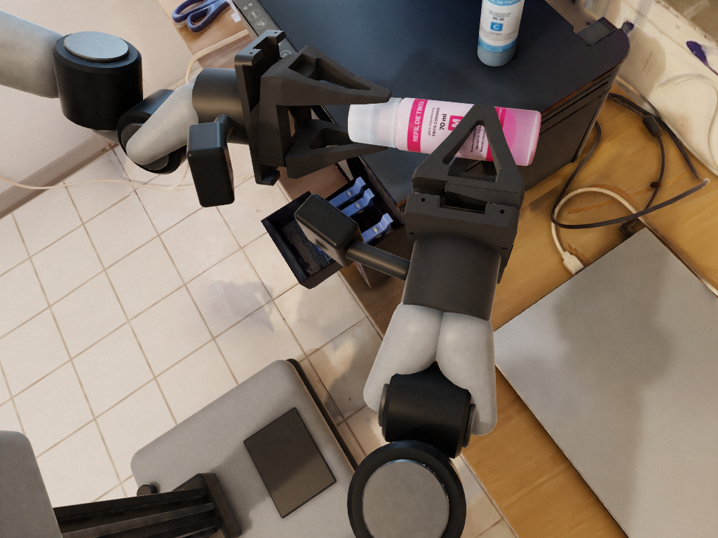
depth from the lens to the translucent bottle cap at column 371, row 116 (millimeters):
365
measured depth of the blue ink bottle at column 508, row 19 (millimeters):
469
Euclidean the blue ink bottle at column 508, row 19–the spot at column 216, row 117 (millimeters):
281
